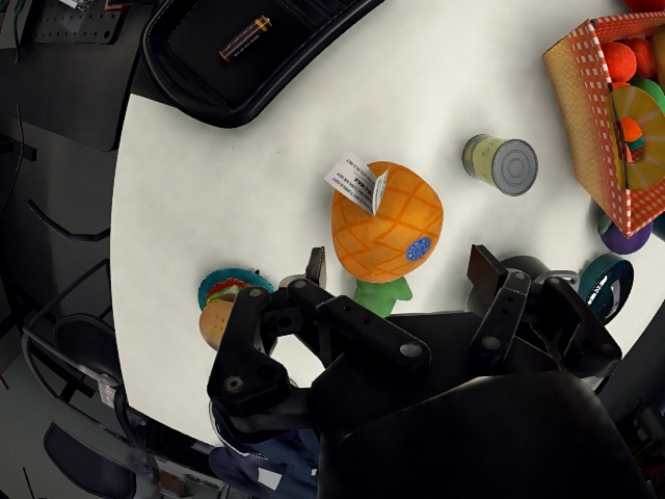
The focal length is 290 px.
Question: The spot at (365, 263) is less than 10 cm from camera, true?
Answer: no

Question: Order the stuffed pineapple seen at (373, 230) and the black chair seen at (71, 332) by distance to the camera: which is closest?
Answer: stuffed pineapple

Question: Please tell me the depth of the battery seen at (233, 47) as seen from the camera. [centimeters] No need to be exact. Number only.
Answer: 19

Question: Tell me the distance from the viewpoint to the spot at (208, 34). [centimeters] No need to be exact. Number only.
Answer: 20

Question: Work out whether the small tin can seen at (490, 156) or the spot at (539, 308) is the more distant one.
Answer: small tin can seen at (490, 156)

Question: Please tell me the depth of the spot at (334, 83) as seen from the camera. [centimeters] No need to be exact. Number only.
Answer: 22

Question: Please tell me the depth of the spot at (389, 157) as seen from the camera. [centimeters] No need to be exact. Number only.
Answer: 24

